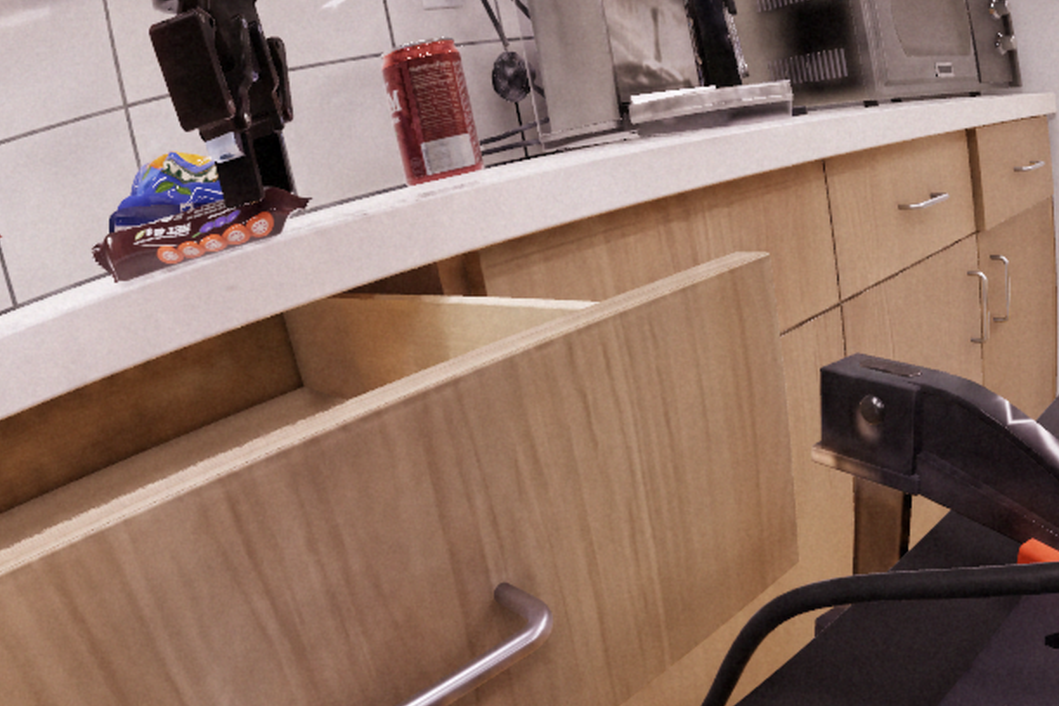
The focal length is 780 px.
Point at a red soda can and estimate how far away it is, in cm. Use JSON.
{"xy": [451, 134], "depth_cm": 50.5}
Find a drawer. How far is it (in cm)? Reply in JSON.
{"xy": [1023, 163], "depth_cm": 110.7}
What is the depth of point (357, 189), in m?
1.05
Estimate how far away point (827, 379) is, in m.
0.20
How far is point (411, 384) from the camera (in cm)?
23.1
